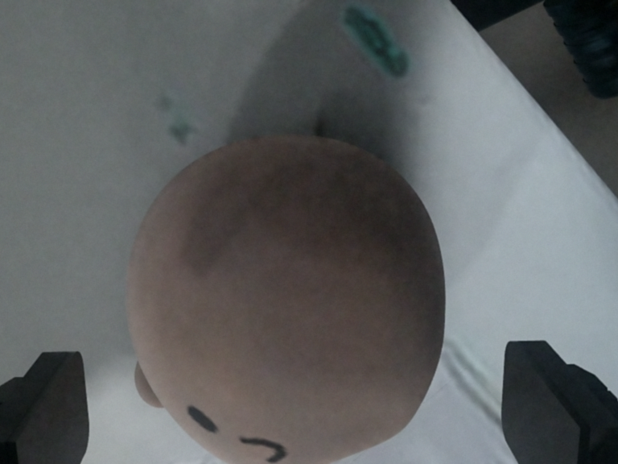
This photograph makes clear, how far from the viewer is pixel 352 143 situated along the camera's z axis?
0.24m

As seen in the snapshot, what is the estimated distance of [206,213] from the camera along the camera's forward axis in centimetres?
17.4

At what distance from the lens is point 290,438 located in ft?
0.57

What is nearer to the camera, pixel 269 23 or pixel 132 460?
pixel 269 23

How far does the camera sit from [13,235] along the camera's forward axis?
0.780ft

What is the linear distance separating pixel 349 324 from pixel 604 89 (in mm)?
376

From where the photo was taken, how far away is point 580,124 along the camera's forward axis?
993 mm

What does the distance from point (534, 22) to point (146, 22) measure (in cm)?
83.8

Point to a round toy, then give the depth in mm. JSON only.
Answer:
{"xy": [329, 277], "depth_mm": 166}

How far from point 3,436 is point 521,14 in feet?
3.15

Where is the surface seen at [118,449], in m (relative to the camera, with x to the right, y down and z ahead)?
(-0.068, 0.077, 0.257)

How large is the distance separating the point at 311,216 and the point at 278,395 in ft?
0.14

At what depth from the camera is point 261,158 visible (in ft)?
0.59

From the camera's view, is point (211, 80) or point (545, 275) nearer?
point (211, 80)

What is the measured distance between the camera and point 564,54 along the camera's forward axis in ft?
3.19

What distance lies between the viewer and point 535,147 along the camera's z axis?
0.24m

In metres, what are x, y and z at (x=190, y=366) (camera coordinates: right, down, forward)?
(-0.029, 0.032, 0.173)

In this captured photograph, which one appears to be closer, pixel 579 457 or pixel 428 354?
pixel 579 457
